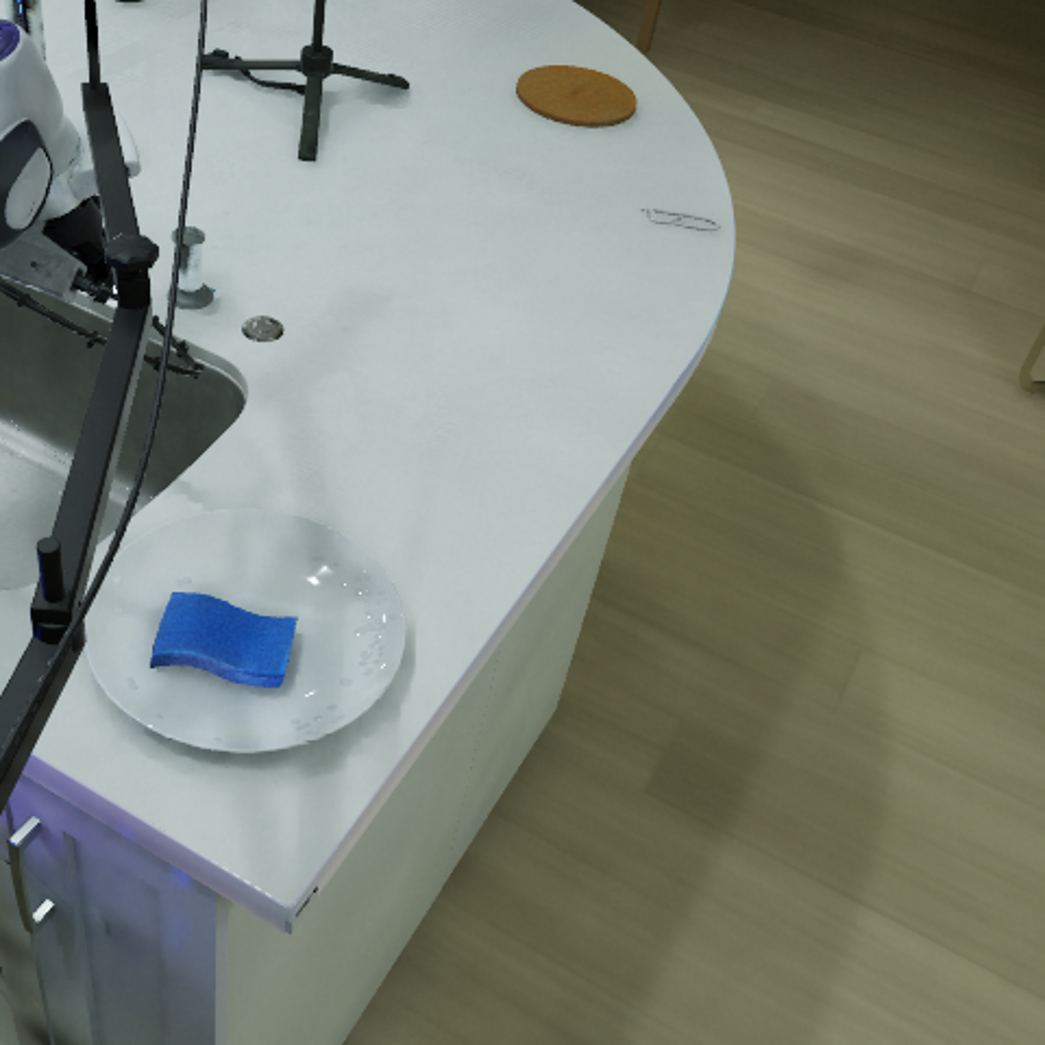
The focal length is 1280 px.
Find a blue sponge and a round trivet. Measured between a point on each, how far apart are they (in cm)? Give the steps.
Blue sponge: at (240, 647), depth: about 106.0 cm
Round trivet: at (562, 83), depth: about 192.6 cm
Gap across the image: about 85.2 cm
Depth gap = 192.6 - 106.0 = 86.6 cm
Straight-line distance = sqrt(gap across the image^2 + depth gap^2) = sqrt(85.2^2 + 86.6^2) = 121.5 cm
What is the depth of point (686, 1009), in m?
1.890
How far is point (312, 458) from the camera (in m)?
1.279
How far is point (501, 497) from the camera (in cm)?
126.5
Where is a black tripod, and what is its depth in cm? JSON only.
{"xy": [310, 64], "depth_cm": 177.9}
